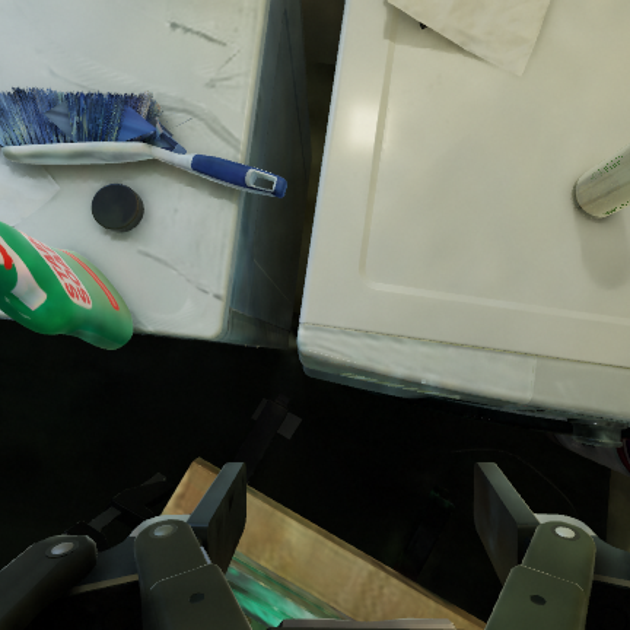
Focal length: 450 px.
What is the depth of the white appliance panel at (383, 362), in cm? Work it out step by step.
Physical size ≈ 22.1 cm
Opposite edges: (297, 351), (533, 383)
Size in the image = √((533 - 297)² + (383 - 351)²) = 238 px
Distance = focal length × physical size / size in the image = 450 × 22.1 / 238 = 41.8 cm
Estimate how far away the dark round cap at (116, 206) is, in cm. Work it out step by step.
Physical size ≈ 5.3 cm
Opposite edges: (99, 189), (135, 225)
Size in the image = √((135 - 99)² + (225 - 189)²) = 51 px
Distance = focal length × physical size / size in the image = 450 × 5.3 / 51 = 46.8 cm
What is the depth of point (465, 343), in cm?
41.5
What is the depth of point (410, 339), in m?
0.413
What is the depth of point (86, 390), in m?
1.382
